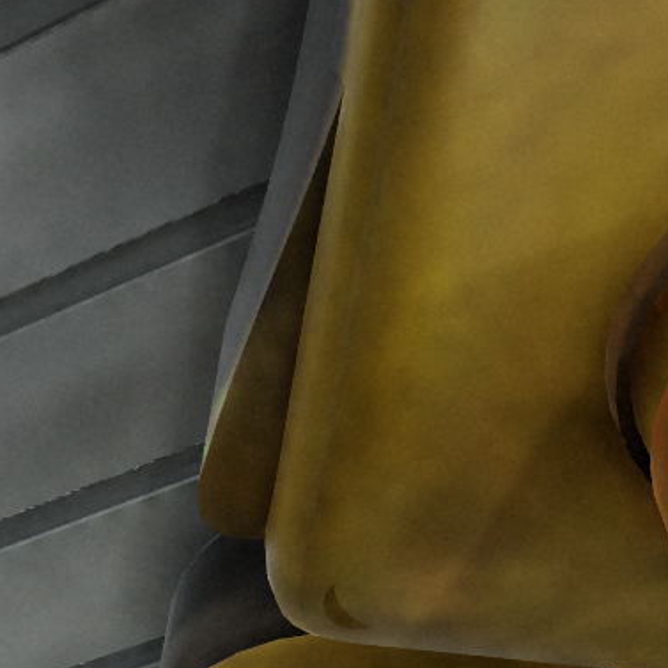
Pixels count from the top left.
Q1. How long would a straight line from the spot at pixel <160, 551> to the spot at pixel <208, 123> be? Use millimeters.
A1. Around 65 mm.

Q2. How far is the spot at pixel <559, 470> from where the picture was taken? Use millimeters.
A2. 88 mm or so.

Q3. How far into the scene is the spot at pixel <372, 108>, counting from the camera? Use millimeters.
A3. The spot at pixel <372, 108> sits about 78 mm away.

Q4. Say the depth of the spot at pixel <160, 551>. Use millimeters.
A4. About 161 mm from the camera.

Q5. Quick one: the spot at pixel <208, 123> or the spot at pixel <13, 447>, which is farther out from the camera?
A5. I think the spot at pixel <13, 447>.

